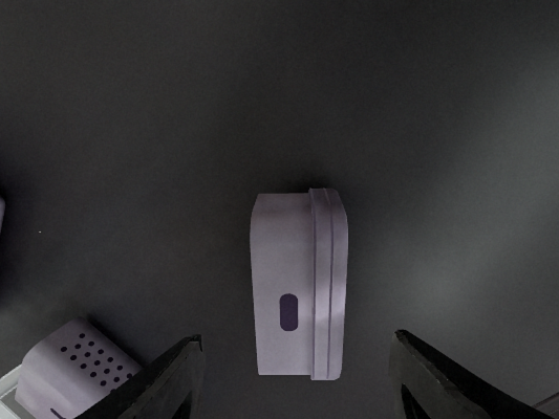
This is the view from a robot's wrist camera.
* **measured depth of the end cap at column 283, row 249:** 10.5 cm.
* **nearer item, pixel column 5, row 185 vs pixel column 327, row 360:** Pixel column 327, row 360.
* **pixel column 396, row 357 distance from lens:** 8.3 cm.
* **the end cap at column 283, row 249 → pixel column 327, row 360 length:** 4.7 cm.
* **range to pixel column 137, row 351:** 23.6 cm.
* **depth to pixel column 229, row 113:** 14.7 cm.
* **pixel column 396, row 357 to pixel column 288, row 133 dist:** 9.5 cm.
* **pixel column 288, row 133 camera depth:** 13.9 cm.
